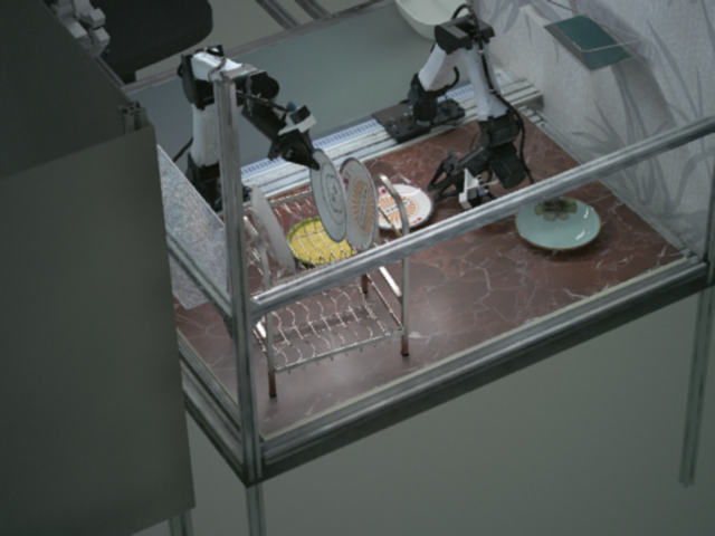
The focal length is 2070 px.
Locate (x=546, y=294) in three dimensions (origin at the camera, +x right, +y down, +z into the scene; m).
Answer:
(0.425, 0.059, 4.648)

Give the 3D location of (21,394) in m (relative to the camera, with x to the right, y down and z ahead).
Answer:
(-0.623, 0.235, 3.837)

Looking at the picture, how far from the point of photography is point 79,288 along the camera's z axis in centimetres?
376.5

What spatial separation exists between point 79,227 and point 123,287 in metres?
0.185

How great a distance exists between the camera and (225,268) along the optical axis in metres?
4.344

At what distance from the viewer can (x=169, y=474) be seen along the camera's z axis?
4169 millimetres

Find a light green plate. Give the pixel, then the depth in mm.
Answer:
[559,221], 4834 mm

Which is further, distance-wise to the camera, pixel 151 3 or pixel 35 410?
pixel 151 3

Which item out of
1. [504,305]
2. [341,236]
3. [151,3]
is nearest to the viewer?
[341,236]

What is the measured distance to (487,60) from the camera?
476.2 centimetres

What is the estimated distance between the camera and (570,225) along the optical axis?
15.824ft

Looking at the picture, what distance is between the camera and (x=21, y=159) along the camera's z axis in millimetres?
4489

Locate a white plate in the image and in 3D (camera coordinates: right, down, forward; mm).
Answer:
[326, 195], at (-65, -152, 4350)

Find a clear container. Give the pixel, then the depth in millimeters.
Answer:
(606, 18), 4825 millimeters

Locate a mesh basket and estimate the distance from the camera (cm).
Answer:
(210, 210), 432.4 cm

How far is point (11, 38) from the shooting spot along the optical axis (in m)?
4.227

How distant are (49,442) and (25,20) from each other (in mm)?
841

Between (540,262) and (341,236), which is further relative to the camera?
(540,262)

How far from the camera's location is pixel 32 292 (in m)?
3.711

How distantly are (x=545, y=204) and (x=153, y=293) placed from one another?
1315mm

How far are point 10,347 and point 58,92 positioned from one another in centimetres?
58.2
